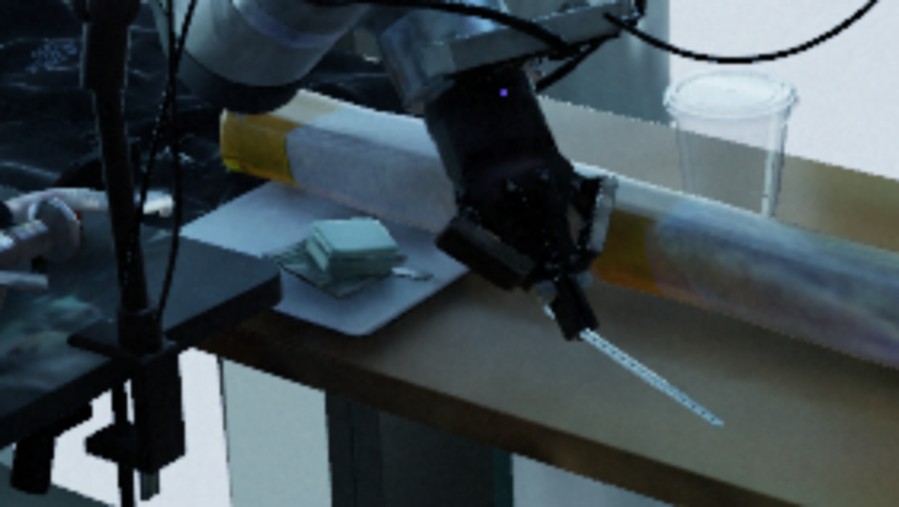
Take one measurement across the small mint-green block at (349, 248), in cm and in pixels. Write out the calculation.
Actual span ~ 6.0 cm
Edges: (310, 248), (398, 248)
Span in pixels = 398 - 310 = 88 px
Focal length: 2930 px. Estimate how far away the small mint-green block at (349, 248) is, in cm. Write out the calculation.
Distance from the camera = focal length * actual span / span in pixels = 2930 * 6.0 / 88 = 199.8 cm
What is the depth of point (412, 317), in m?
1.986
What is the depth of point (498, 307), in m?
1.995
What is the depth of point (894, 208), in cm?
212.3
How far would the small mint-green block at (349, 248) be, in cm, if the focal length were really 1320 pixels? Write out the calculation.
Distance from the camera = focal length * actual span / span in pixels = 1320 * 6.0 / 88 = 90.0 cm
